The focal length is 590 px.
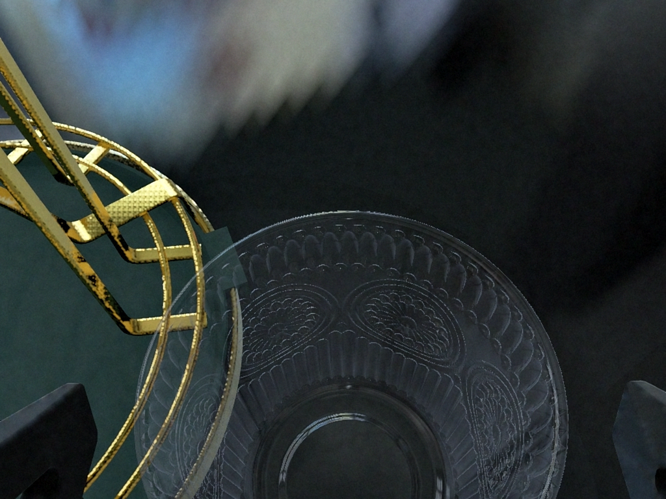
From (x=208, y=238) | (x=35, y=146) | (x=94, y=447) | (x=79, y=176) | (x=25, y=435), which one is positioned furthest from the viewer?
(x=208, y=238)

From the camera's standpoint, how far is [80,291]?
0.741 ft

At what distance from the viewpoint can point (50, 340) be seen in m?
0.21

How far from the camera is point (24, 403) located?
0.20 m

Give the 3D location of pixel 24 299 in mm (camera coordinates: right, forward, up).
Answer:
(-118, 224, -19)

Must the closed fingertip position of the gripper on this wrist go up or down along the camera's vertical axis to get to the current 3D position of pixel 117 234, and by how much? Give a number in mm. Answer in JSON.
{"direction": "up", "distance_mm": 34}

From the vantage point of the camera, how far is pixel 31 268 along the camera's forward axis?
0.23 meters

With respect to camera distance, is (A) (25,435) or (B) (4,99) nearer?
(A) (25,435)

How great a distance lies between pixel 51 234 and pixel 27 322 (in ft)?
0.34

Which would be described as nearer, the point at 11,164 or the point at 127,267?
the point at 11,164

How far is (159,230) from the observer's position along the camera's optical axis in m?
0.24

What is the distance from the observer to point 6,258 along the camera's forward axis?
0.769 feet

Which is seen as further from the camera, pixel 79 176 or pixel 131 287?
pixel 131 287

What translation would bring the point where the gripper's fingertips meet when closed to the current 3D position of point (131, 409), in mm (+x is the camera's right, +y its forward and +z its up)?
(-73, 92, -25)

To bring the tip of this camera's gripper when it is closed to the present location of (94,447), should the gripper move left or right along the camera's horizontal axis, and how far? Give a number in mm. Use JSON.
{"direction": "left", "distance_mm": 49}

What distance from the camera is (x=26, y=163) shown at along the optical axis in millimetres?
256

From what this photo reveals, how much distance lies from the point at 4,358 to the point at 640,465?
0.671 ft

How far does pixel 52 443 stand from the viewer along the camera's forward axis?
9.5cm

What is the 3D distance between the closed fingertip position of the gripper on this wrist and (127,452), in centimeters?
11.6

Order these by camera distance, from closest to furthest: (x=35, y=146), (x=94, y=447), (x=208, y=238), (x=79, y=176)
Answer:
1. (x=94, y=447)
2. (x=79, y=176)
3. (x=35, y=146)
4. (x=208, y=238)

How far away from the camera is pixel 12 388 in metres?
0.21

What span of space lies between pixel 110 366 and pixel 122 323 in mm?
41

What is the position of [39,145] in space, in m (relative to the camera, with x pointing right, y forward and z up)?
(-0.097, 0.195, 0.035)

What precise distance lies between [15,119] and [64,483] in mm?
130

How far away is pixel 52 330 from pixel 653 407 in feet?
0.65

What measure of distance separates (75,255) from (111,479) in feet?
0.28

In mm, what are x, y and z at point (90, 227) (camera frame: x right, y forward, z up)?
(-83, 201, 7)
